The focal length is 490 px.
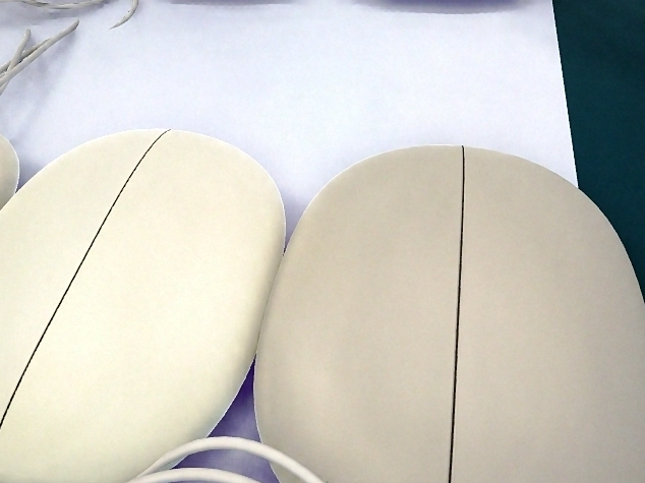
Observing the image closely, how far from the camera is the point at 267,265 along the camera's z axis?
0.410 feet

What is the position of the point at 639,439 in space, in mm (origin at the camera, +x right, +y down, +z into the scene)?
(60, 37, 92)

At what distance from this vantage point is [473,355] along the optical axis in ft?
0.32

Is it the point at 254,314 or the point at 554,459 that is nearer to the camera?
the point at 554,459

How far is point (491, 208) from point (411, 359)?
1.71 inches

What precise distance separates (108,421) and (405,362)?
61 millimetres

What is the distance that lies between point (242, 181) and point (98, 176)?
0.130 feet

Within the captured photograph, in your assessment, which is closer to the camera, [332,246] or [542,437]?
[542,437]

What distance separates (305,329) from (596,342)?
6.0cm

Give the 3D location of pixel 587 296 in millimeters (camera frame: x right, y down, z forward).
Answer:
(57, 12, 106)

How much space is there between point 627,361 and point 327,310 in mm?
62

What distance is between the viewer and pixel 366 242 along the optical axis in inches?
4.59

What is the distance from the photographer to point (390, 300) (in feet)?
0.35

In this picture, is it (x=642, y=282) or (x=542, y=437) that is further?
(x=642, y=282)

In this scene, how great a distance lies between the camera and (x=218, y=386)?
107 millimetres

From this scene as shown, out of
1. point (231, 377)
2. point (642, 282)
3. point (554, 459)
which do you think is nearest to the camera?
point (554, 459)

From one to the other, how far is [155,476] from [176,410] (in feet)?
0.04

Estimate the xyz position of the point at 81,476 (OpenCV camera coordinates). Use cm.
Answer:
(-4.8, 4.7, 9.7)

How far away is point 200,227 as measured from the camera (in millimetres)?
124

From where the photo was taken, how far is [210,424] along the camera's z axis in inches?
4.17

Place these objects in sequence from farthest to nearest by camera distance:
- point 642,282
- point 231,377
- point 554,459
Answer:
point 642,282 > point 231,377 > point 554,459

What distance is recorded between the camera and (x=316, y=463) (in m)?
0.09

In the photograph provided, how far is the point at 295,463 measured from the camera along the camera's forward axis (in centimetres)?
9.3
